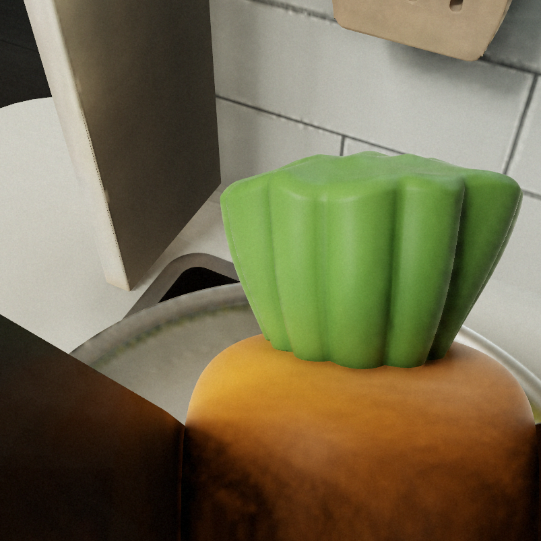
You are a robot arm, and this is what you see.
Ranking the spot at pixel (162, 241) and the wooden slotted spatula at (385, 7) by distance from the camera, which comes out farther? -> spot at pixel (162, 241)
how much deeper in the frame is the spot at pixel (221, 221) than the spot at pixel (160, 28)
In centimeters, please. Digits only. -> 5.7
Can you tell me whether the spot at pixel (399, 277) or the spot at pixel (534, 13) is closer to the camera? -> spot at pixel (399, 277)
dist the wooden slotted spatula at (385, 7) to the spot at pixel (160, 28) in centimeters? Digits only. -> 6.5
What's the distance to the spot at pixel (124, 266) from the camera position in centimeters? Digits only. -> 23.1
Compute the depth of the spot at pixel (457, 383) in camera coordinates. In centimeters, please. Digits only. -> 6.6
